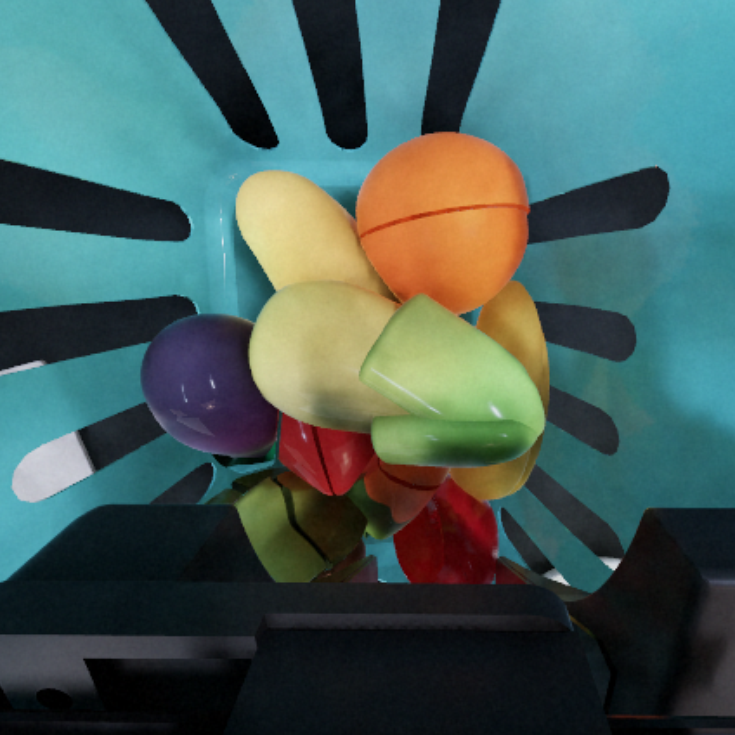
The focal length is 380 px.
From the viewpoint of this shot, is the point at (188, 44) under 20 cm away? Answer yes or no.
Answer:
yes
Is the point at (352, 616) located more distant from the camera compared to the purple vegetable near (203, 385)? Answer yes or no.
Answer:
no
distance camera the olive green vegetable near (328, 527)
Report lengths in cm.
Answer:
Somewhere near 13.3 cm.
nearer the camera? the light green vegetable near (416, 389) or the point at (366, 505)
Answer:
The light green vegetable near (416, 389) is nearer.
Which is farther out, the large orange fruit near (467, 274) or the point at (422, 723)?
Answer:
The large orange fruit near (467, 274).
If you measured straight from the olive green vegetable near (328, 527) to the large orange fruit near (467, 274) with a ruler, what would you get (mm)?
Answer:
Approximately 92 mm.
